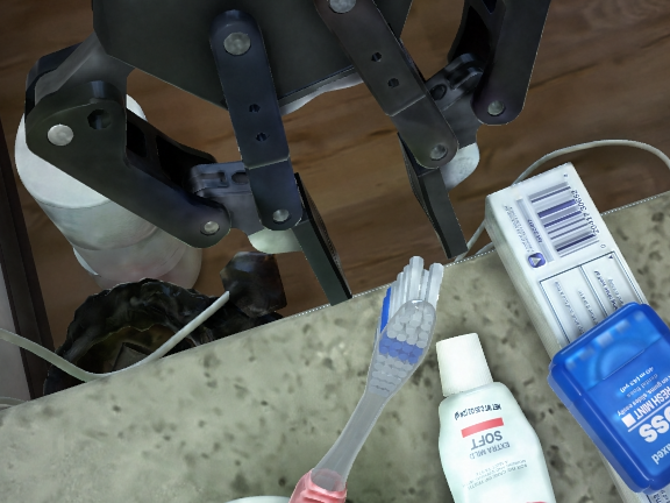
depth from camera for the small white tube at (489, 418)
Give it in centimeters. No need to be exact. Digits only.
35
From the camera, how far is the long white box at (563, 222), in centimeters? No need to be exact. Digits only.
36
What distance is there between the long white box at (563, 222) and the blue floss pack at (650, 410), in centimeters? No need to be exact. Digits only.
8
